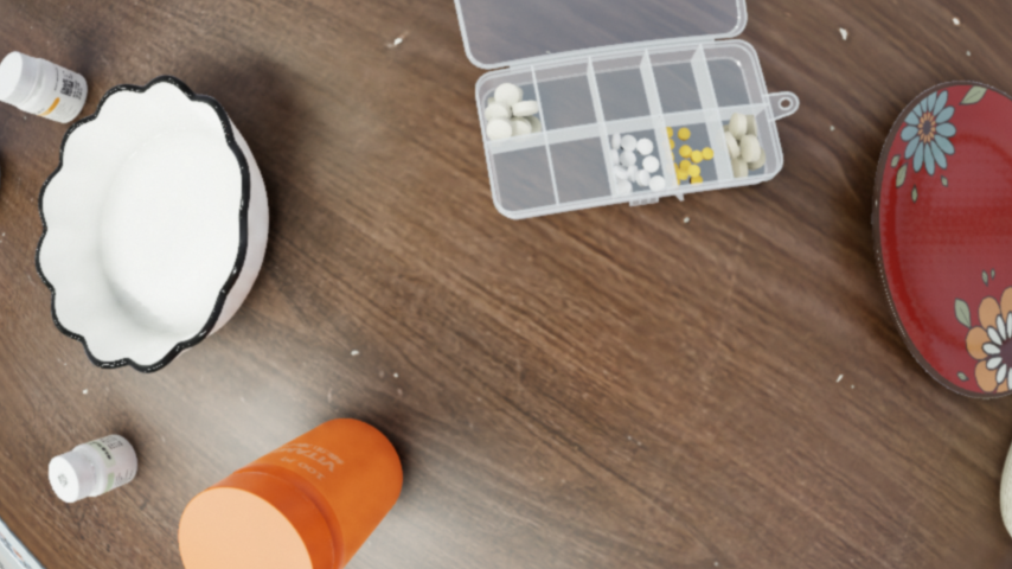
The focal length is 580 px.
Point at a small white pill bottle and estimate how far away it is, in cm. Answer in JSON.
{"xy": [117, 471], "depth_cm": 26.4}
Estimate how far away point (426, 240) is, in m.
0.26
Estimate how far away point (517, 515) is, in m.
0.26
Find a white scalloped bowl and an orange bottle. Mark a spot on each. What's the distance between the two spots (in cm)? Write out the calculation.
White scalloped bowl: pixel (123, 217), depth ≈ 27.2 cm
Orange bottle: pixel (343, 451), depth ≈ 22.0 cm
Difference across the image ≈ 17.8 cm
Depth difference = 27.2 - 22.0 = 5.2 cm
Straight-line distance = √(difference across the image² + depth difference²) = √(17.8² + 5.2²) = 18.5 cm
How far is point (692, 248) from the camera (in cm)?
24.5
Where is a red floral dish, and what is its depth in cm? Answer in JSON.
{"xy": [1010, 262], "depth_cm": 21.5}
